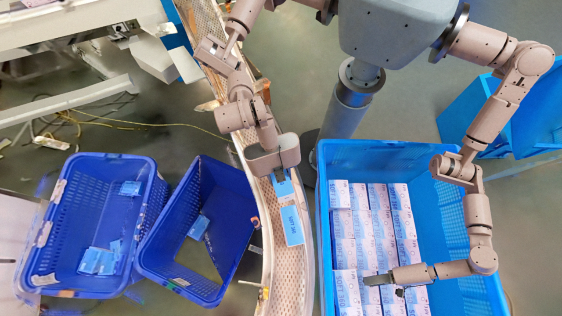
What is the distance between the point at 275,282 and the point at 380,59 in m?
0.799

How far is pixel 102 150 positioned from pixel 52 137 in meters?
0.392

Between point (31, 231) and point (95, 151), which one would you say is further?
point (95, 151)

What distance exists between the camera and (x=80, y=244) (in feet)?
5.108

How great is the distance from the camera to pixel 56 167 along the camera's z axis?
6.001 ft

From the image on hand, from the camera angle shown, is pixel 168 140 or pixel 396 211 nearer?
pixel 396 211

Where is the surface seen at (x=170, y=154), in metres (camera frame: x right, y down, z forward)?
(-0.790, -0.027, 1.884)

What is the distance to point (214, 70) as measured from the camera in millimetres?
747

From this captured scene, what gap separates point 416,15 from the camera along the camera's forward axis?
2.198 ft

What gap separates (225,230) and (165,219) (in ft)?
1.332

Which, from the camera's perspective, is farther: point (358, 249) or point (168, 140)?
point (168, 140)

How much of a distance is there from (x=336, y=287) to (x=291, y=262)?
0.241m

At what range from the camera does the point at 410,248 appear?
1.113 meters

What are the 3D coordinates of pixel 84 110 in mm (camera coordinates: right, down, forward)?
(-1491, -361, 2001)

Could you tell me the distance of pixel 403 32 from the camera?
28.35 inches

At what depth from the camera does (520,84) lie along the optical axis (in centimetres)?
70.8

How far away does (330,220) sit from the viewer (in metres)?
1.202
